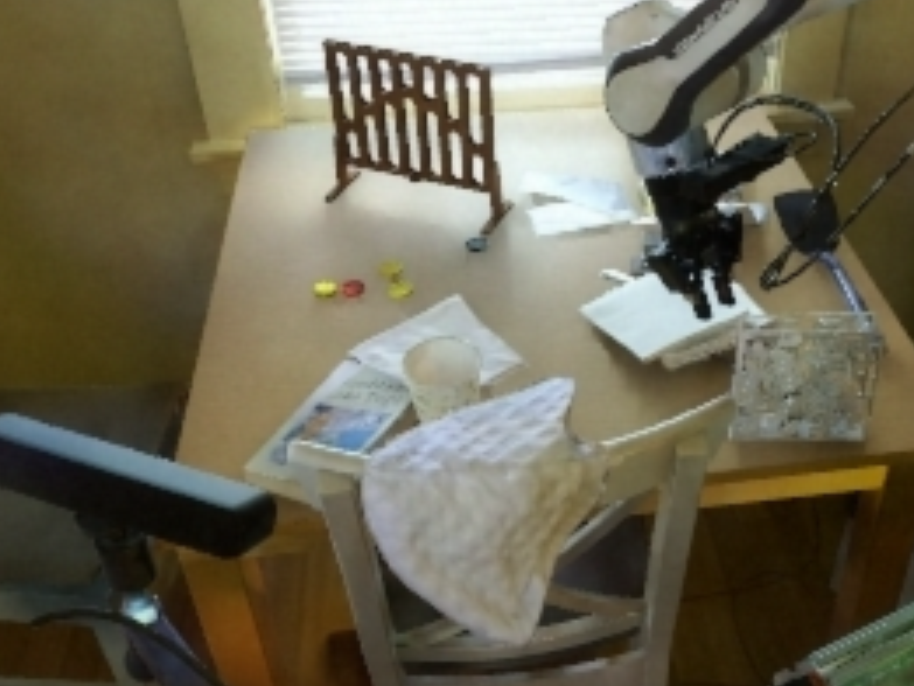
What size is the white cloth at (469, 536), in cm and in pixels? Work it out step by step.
Actual size: about 21.6 cm
Opposite edges: (393, 573), (608, 471)
Apparent size = sqrt((608 - 393)^2 + (573 - 471)^2) = 238 px
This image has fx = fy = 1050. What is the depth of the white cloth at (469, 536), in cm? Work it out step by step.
Distance from the camera = focal length * actual size / apparent size = 1050 * 21.6 / 238 = 95.3 cm
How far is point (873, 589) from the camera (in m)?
1.372
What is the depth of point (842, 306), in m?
1.412
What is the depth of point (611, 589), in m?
1.322
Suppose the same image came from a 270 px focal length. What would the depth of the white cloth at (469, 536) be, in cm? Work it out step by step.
Distance from the camera = focal length * actual size / apparent size = 270 * 21.6 / 238 = 24.5 cm
